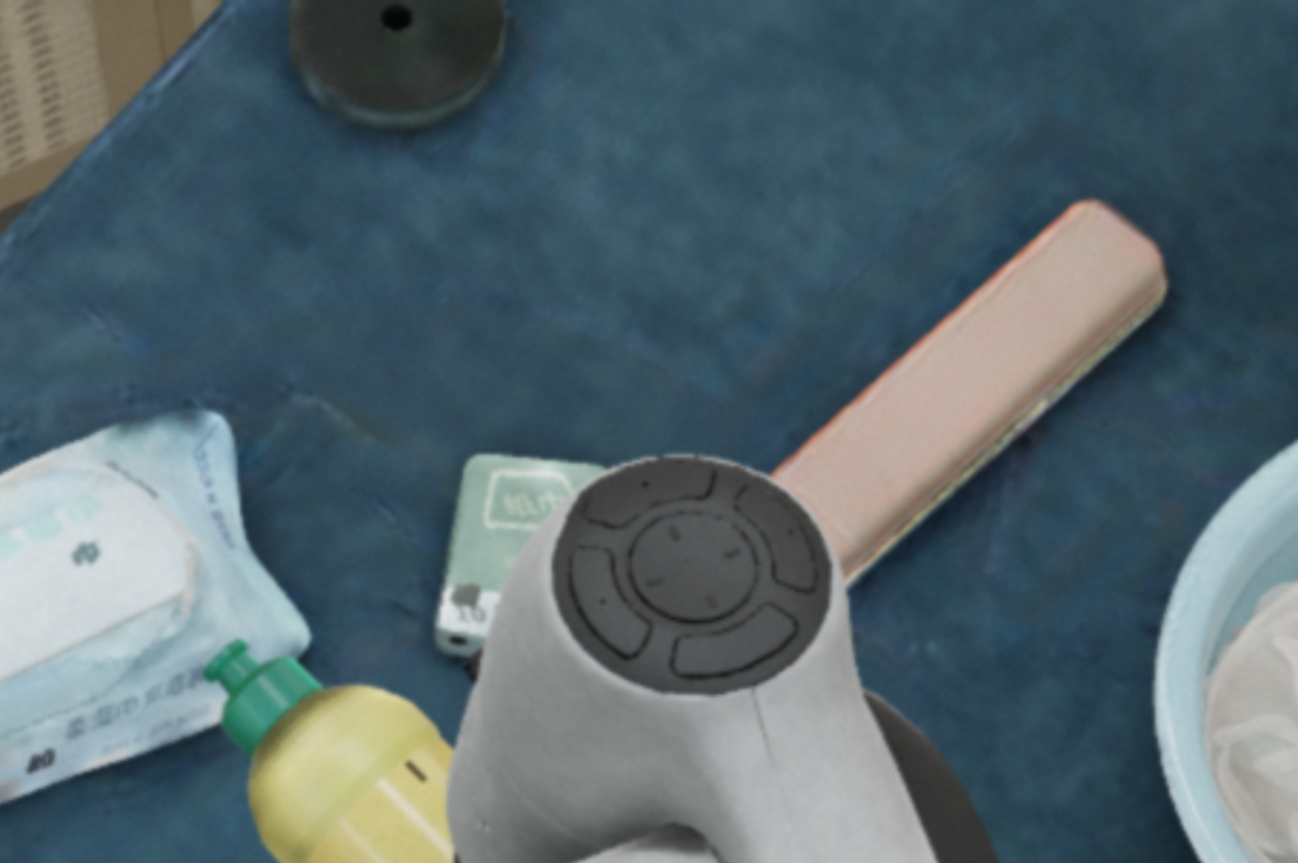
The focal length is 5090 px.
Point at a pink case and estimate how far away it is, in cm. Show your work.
Pixel: (993, 384)
Edge pixels: (929, 334), (1014, 428)
Size in pixels = √((1014 − 929)² + (428 − 334)²) = 127 px
True size ≈ 4.7 cm
Depth = focal length × true size ÷ size in pixels = 5090 × 4.7 ÷ 127 = 188.4 cm
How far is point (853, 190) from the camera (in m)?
1.931
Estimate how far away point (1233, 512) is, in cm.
176.4
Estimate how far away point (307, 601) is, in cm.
184.6
